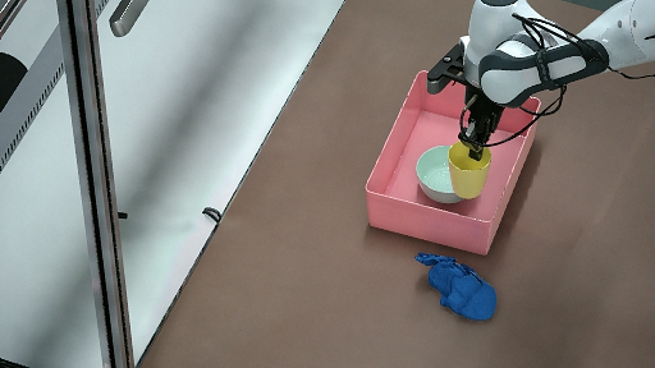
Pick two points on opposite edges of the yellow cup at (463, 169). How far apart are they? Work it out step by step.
Real size ≈ 6.9 cm
Opposite edges: (449, 166), (487, 175)
Apparent size = √((487 - 449)² + (175 - 166)²) = 39 px
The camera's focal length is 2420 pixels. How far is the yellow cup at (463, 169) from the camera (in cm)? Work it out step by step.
Depth = focal length · real size / apparent size = 2420 · 6.9 / 39 = 428.2 cm
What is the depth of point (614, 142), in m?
4.540
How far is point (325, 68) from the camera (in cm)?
467.5
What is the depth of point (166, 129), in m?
4.590
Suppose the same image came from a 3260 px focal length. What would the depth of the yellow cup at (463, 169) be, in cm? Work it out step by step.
Depth = focal length · real size / apparent size = 3260 · 6.9 / 39 = 576.8 cm
